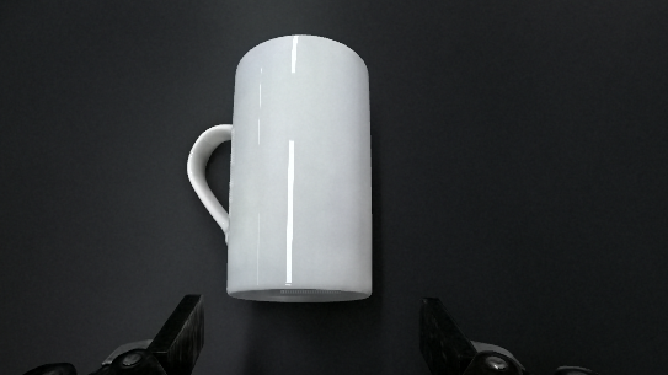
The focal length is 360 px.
* **the spot at pixel (x=646, y=214) vs the white mug at (x=281, y=90) farther:** The spot at pixel (x=646, y=214).
* **the spot at pixel (x=206, y=1) vs the spot at pixel (x=233, y=258) farther:** The spot at pixel (x=206, y=1).
* **depth reading for the spot at pixel (x=506, y=245):** 23.9 centimeters.
* **farther target (the spot at pixel (x=14, y=28), the spot at pixel (x=582, y=9)):** The spot at pixel (x=582, y=9).
* **the spot at pixel (x=620, y=123) z distance from camera:** 28.6 centimeters.
* **3D dist the white mug at (x=281, y=90) to the spot at pixel (x=206, y=1):** 21.0 centimeters.
* **true distance the spot at pixel (x=233, y=258) to the spot at pixel (x=646, y=214):** 25.9 centimeters.
